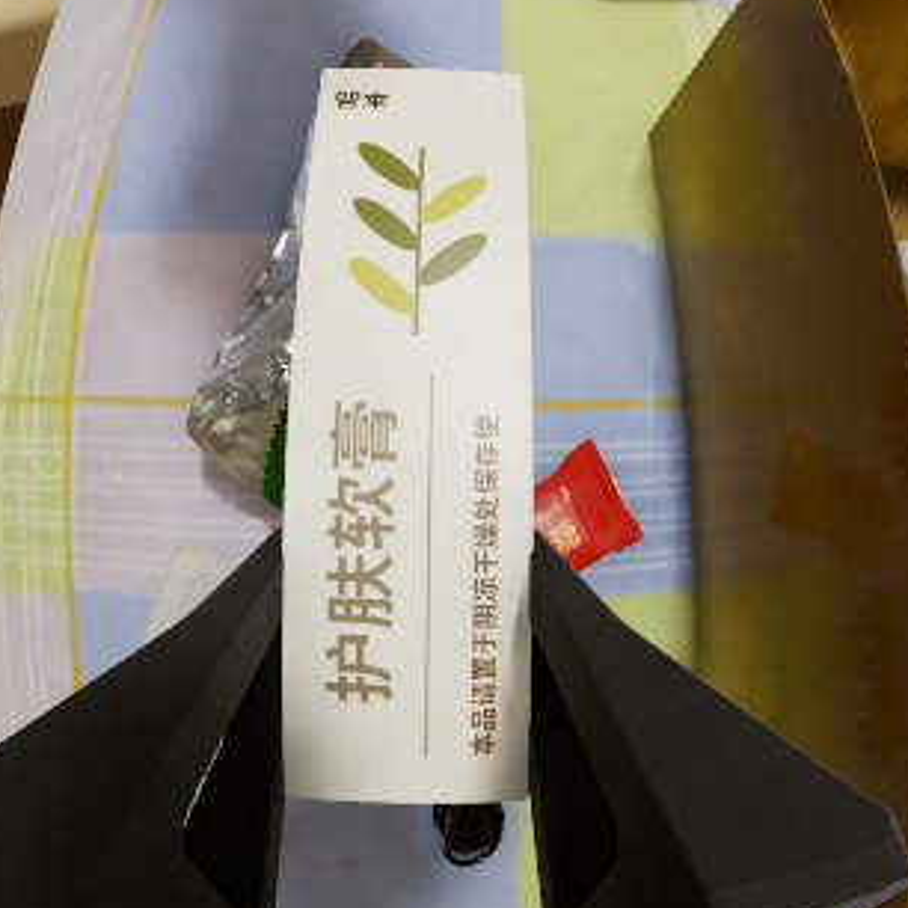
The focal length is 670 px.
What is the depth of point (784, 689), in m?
0.180
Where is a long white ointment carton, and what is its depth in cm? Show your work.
Pixel: (419, 600)
Opposite edges: (287, 436), (534, 436)
Size in the image = 534 - 287 = 247 px
Real size ≈ 3.7 cm
Depth = focal length * real size / size in the image = 670 * 3.7 / 247 = 10.0 cm
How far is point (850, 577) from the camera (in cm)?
15.2
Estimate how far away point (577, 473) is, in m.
0.234
